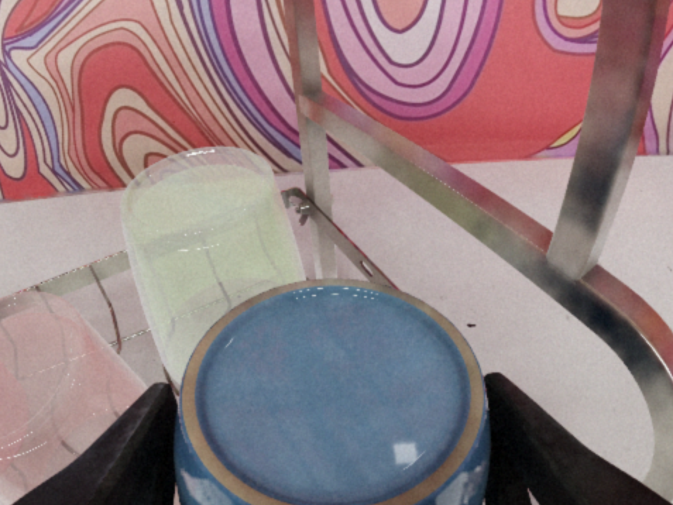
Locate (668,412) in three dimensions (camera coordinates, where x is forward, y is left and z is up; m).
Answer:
(0.088, -0.086, -0.043)

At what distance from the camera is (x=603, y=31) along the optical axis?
0.072 meters

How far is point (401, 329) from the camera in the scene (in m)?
0.083

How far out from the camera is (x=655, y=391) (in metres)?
0.091

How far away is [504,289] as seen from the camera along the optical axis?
12.15 inches

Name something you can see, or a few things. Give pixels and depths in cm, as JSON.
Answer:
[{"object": "blue mug", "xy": [281, 471], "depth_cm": 6.0}, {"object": "silver dish rack", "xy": [663, 385], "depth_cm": 8.8}]

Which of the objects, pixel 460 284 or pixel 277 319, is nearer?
pixel 277 319

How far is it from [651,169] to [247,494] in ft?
1.762

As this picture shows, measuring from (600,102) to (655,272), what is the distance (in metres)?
0.311

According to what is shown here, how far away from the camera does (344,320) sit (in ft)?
0.279

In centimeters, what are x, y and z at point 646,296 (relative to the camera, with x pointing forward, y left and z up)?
(28.9, -24.1, -3.9)

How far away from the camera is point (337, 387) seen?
7.3 cm

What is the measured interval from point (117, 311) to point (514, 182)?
1.218 feet

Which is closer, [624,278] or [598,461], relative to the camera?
[598,461]

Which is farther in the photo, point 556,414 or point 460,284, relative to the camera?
point 460,284

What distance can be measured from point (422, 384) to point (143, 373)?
24.5cm

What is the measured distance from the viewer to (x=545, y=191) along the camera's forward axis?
39.7 centimetres

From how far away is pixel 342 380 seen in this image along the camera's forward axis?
0.074 meters
